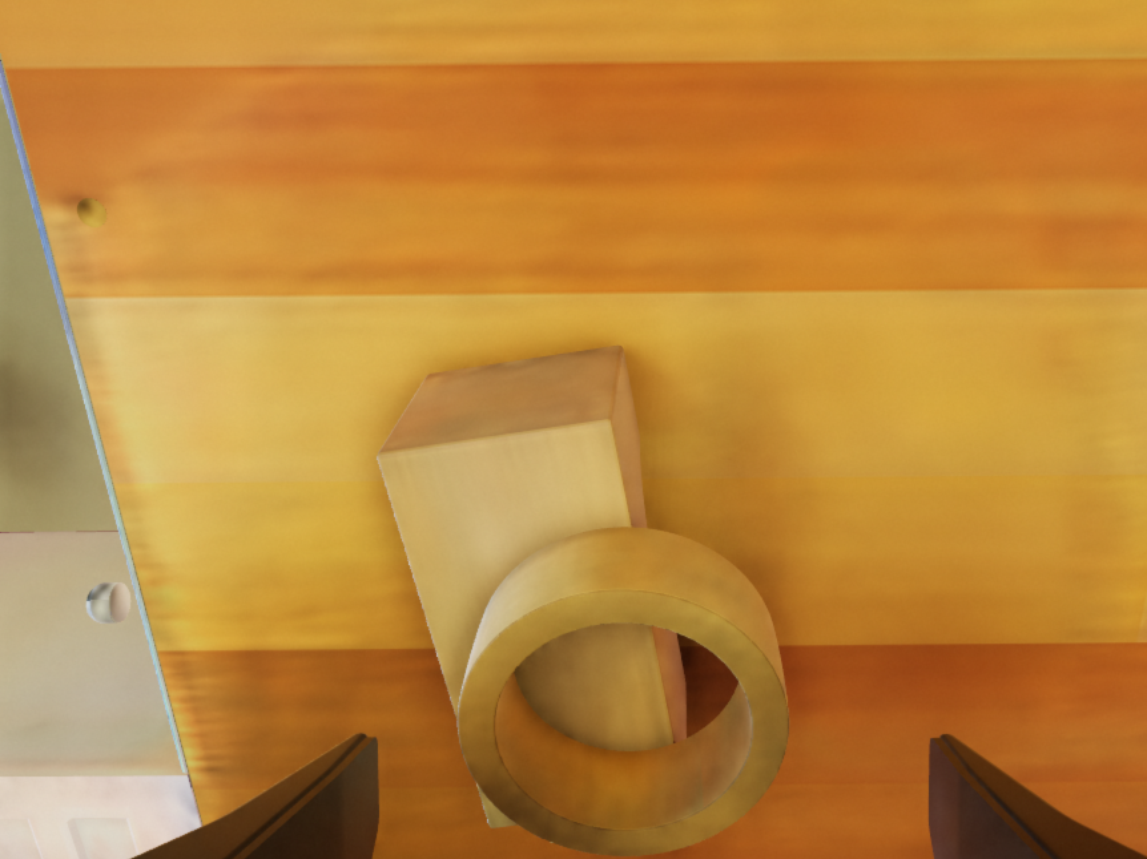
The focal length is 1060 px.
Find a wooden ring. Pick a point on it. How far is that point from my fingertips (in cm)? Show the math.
Where the fingertips would meet: pixel (653, 782), depth: about 13.0 cm
Wooden ring: pixel (707, 787), depth: about 13.4 cm
Forward = object depth - fingertip depth = 13.4 - 13.0 = 0.4 cm
Right of the fingertips: about 0.7 cm
Down from the fingertips: about 0.2 cm
Straight-line distance = sqrt(forward^2 + right^2 + down^2) = sqrt(0.4^2 + 0.7^2 + 0.2^2) = 0.8 cm
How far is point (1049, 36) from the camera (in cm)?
13.5
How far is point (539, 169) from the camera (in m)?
0.14
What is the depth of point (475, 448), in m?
0.13
